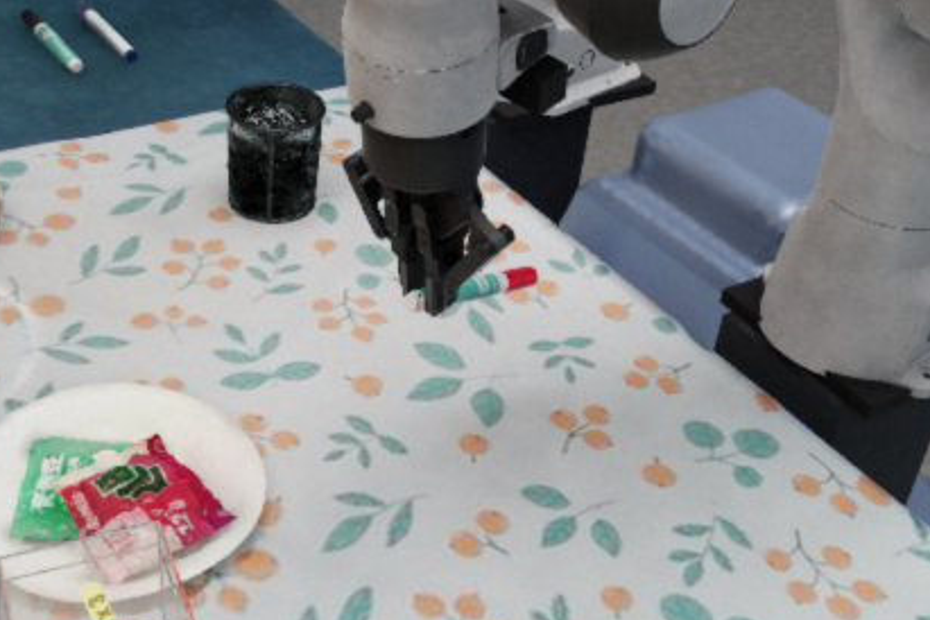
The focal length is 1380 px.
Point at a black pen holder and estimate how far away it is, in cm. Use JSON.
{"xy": [293, 193], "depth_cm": 124.0}
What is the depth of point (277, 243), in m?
1.227
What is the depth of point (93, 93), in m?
1.433
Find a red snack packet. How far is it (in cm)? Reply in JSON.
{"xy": [132, 489], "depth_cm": 93.0}
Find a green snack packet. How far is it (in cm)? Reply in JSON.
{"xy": [35, 517], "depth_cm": 92.4}
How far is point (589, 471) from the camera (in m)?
1.009
